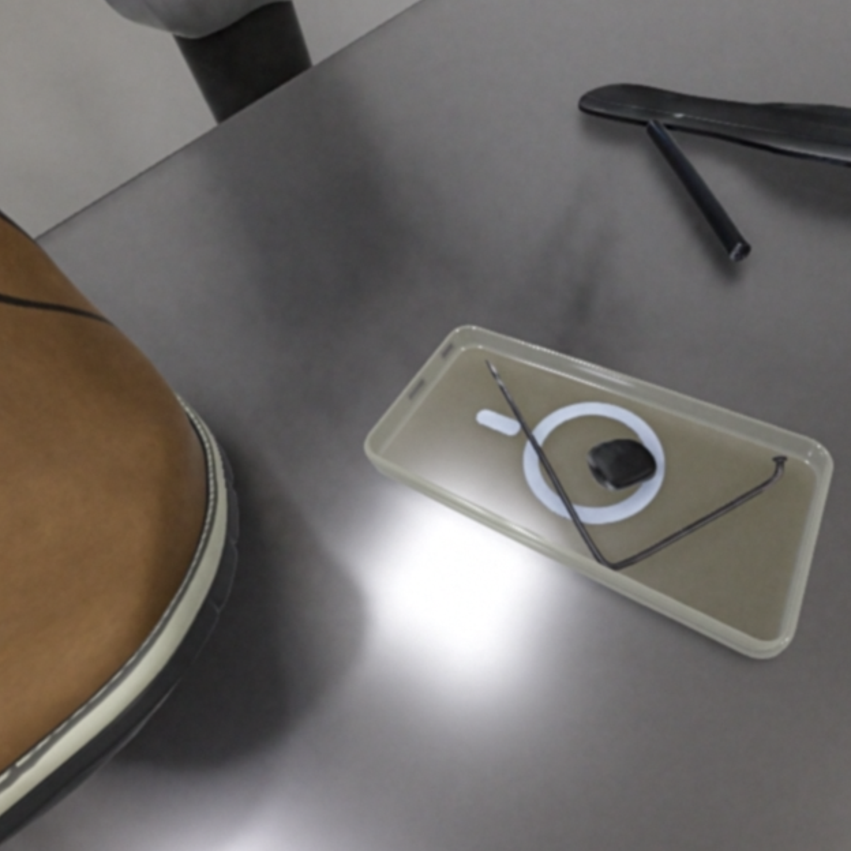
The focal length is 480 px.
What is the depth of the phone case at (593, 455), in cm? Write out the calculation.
True size ≈ 16.5 cm
Endpoints: (420, 370), (811, 562)
Apparent size = √((811 − 420)² + (562 − 370)²) = 436 px
Distance = focal length × true size ÷ apparent size = 480 × 16.5 ÷ 436 = 18.2 cm
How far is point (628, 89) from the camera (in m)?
0.358
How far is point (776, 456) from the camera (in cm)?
17.4
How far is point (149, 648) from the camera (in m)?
0.108
